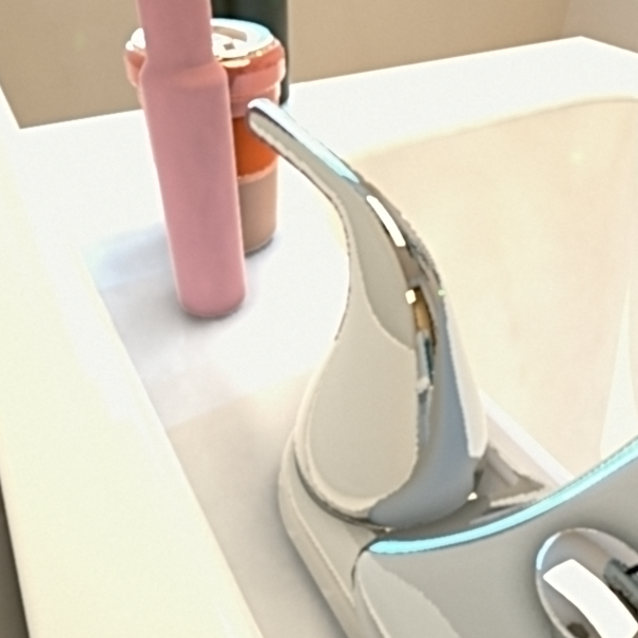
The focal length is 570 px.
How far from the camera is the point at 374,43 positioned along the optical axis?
1.756 meters

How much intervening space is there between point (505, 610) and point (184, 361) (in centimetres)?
11.1

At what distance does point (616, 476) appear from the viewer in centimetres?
9.5

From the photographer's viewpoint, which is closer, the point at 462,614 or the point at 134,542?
the point at 134,542

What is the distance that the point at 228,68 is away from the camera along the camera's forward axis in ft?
0.535

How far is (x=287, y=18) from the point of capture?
30.3 cm

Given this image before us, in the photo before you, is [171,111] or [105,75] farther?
[105,75]

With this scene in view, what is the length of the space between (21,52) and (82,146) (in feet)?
4.247

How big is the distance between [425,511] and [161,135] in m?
0.110

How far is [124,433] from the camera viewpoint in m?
0.078

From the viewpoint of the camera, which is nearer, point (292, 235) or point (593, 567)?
point (593, 567)

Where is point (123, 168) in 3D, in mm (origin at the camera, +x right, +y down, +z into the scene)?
(-90, -71, 267)

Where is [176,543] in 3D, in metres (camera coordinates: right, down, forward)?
(-0.015, 0.024, 0.067)

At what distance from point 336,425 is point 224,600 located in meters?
0.050

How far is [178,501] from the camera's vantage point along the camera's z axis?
0.071 meters

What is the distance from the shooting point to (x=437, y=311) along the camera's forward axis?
0.099m

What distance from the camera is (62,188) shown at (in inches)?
9.92
